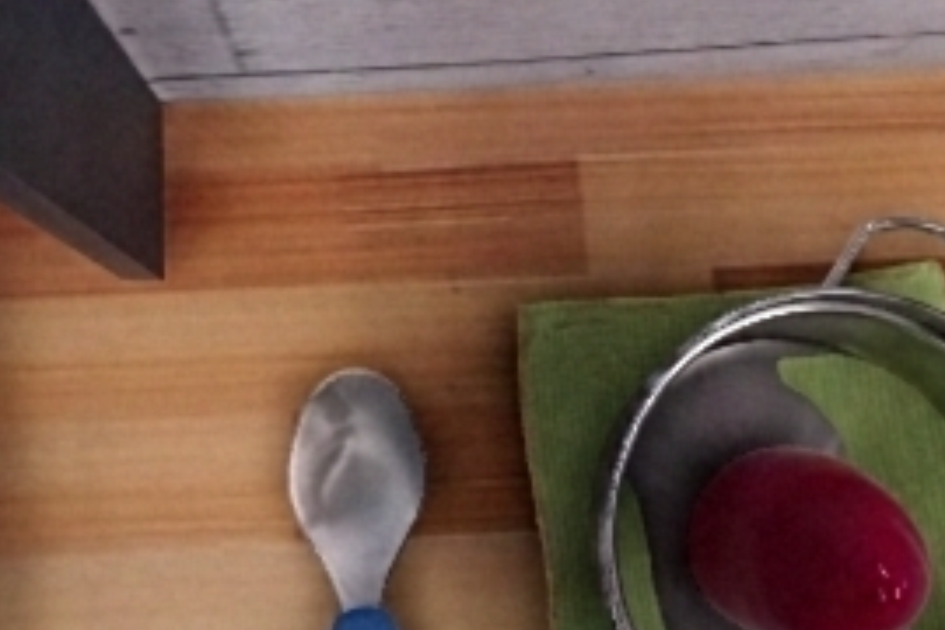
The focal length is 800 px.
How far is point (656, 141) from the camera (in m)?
0.204
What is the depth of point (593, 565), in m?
0.179
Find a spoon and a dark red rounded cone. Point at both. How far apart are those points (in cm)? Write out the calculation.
Spoon: at (365, 428), depth ≈ 18.8 cm
Dark red rounded cone: at (824, 530), depth ≈ 14.6 cm
Difference across the image ≈ 8.7 cm
Depth difference = 18.8 - 14.6 = 4.2 cm
Straight-line distance = sqrt(difference across the image^2 + depth difference^2) = sqrt(8.7^2 + 4.2^2) = 9.7 cm
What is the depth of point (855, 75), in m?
0.207
